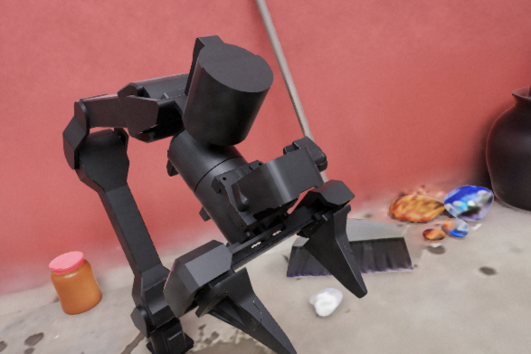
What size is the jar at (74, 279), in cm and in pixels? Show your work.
True size ≈ 13.2 cm
Edges: (64, 253), (86, 311)
Apparent size = √((86 − 64)² + (311 − 253)²) = 62 px
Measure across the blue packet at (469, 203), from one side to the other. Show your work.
True size ≈ 8.8 cm
Edges: (469, 185), (469, 220)
Apparent size = 220 − 185 = 35 px
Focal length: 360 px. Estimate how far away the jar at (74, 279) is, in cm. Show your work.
Distance from the camera = focal length × true size / apparent size = 360 × 13.2 / 62 = 76.6 cm
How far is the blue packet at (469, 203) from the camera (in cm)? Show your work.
Distance from the camera = focal length × true size / apparent size = 360 × 8.8 / 35 = 90.5 cm
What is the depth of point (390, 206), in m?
0.988
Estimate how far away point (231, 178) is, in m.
0.295
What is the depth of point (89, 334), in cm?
71.5
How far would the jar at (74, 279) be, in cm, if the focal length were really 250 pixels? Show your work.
Distance from the camera = focal length × true size / apparent size = 250 × 13.2 / 62 = 53.2 cm
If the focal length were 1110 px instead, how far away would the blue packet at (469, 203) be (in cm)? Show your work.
Distance from the camera = focal length × true size / apparent size = 1110 × 8.8 / 35 = 279.1 cm
